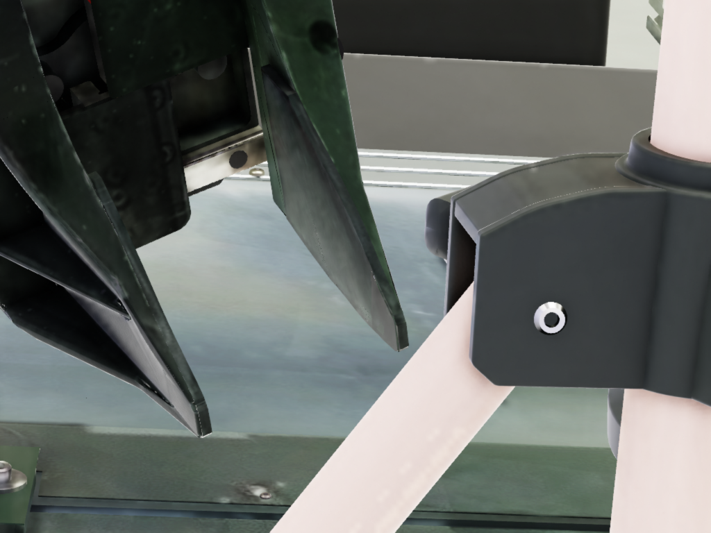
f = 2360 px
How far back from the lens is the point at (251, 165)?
about 67cm

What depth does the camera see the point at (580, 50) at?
about 244cm

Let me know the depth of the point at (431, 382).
about 30cm

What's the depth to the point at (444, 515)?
about 88cm

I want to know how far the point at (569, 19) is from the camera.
about 243cm

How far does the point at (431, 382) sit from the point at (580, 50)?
about 216cm

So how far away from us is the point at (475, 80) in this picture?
about 233cm

